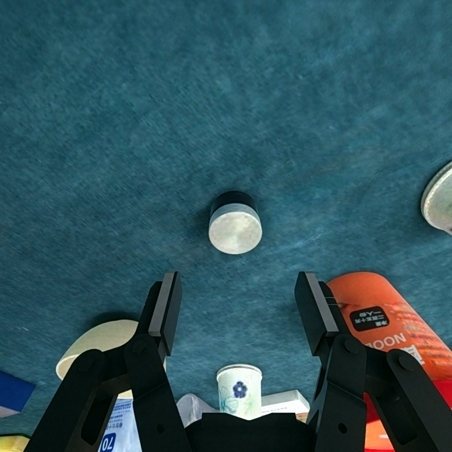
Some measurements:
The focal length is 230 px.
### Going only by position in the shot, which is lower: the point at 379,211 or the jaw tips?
the jaw tips

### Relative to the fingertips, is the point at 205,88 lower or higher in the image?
higher

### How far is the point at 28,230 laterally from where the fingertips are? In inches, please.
left 7.5

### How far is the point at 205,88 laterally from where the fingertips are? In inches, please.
left 0.8

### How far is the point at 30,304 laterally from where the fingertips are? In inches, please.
left 9.6

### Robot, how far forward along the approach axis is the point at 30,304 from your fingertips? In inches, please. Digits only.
3.2

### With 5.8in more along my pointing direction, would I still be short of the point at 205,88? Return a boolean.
false

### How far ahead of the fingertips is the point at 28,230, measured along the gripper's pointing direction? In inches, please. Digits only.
3.2

